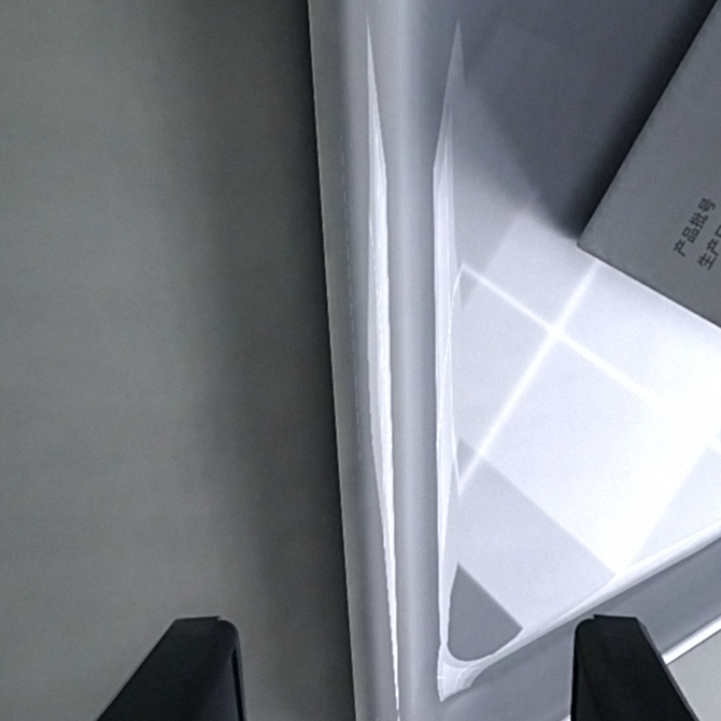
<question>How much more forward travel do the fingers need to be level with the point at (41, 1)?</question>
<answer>Still 26 mm.</answer>
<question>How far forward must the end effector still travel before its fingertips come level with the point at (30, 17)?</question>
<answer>About 25 mm.</answer>
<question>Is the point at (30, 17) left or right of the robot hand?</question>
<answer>Left, judging by the image.</answer>
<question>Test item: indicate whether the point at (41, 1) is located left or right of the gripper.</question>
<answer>My answer: left.</answer>
